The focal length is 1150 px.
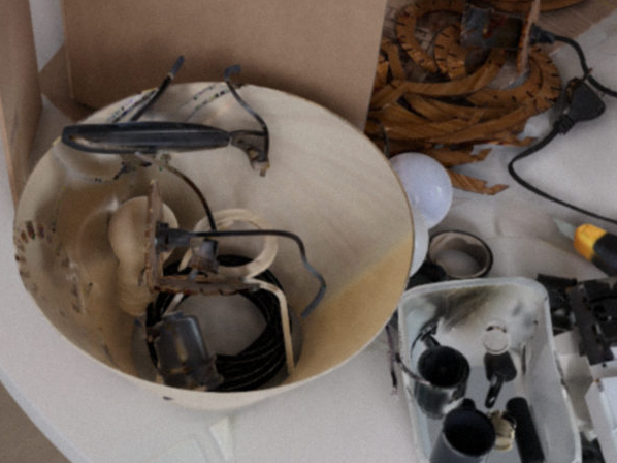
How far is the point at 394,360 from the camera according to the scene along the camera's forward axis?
0.648 metres

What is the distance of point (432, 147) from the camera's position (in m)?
0.813

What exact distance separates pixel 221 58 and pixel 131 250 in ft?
0.493

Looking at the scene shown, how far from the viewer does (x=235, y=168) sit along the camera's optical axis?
2.365 ft

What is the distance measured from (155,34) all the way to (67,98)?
0.121 m

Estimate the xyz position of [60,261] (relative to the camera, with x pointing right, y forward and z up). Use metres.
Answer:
(-0.142, 0.655, -0.017)

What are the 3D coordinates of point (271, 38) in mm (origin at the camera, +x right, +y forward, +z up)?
(-23, 714, 120)

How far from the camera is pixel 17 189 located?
69.0 centimetres

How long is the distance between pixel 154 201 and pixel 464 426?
214 mm

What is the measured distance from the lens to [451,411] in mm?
637

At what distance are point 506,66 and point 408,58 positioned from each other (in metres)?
0.077

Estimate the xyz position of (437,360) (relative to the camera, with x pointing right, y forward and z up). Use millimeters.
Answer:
(77, 690, -76)

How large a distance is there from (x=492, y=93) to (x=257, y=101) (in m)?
0.241

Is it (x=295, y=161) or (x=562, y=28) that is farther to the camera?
(x=562, y=28)

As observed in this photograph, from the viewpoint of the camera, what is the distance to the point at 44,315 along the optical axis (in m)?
0.583

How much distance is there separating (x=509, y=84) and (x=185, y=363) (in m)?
0.397

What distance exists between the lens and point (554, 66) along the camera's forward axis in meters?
0.899

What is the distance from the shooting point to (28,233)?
2.064 ft

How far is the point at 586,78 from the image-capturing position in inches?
34.41
